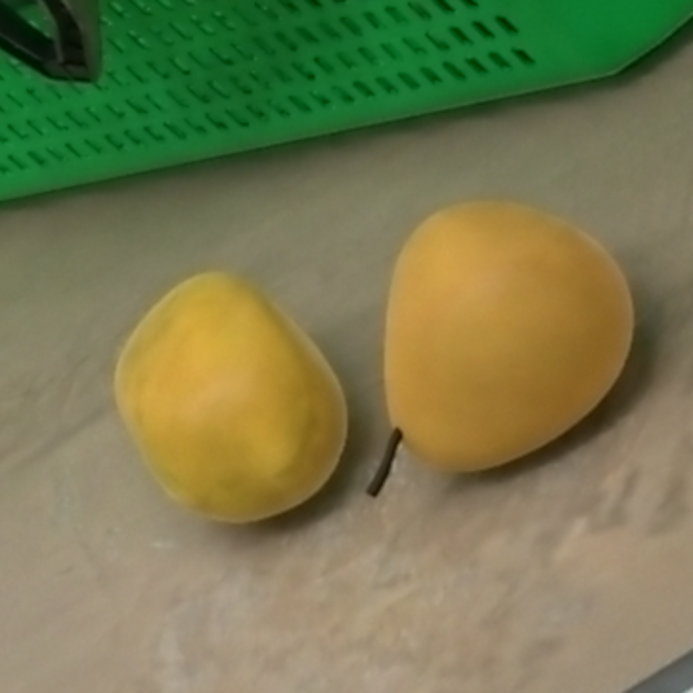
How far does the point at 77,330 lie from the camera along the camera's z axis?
3.441ft

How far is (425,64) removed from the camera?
3.243 feet

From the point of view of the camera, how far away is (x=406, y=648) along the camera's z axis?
0.869m

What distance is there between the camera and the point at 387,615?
88.2cm

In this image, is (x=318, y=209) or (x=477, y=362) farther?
(x=318, y=209)

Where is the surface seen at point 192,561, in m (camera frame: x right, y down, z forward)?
(-0.037, 0.051, 0.941)

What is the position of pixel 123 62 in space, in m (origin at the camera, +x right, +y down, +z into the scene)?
(-0.058, -0.073, 1.025)

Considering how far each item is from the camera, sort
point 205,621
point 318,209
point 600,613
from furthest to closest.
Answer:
point 318,209, point 205,621, point 600,613

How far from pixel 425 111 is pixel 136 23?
7.7 cm

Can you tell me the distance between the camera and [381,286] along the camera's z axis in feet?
3.214

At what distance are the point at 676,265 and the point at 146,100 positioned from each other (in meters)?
0.184

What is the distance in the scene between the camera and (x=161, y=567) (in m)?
0.946

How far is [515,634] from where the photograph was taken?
0.851 metres

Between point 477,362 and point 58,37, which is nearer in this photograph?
point 477,362

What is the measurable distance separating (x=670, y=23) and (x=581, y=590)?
18.1cm

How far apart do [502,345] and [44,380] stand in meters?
0.213

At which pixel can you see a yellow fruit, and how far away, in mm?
(464, 297), 861 mm

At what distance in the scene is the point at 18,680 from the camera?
3.107 ft
